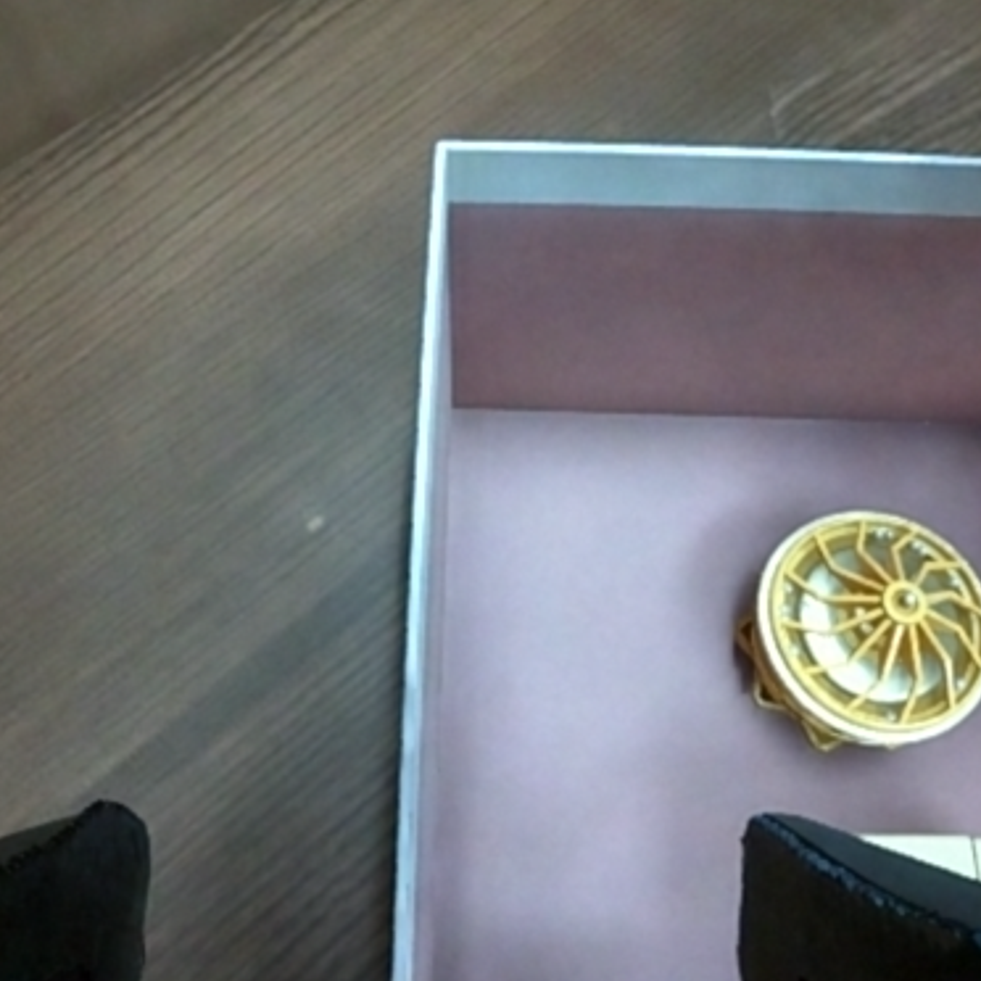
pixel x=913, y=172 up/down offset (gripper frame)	Up by 6.6 centimetres.
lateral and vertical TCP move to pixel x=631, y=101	Right by 4.3 centimetres, up by 9.9 centimetres.
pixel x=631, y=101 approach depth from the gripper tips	24.9 centimetres.
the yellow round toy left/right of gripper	Right.
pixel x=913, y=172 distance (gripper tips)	15.3 centimetres.
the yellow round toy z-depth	20.9 centimetres.
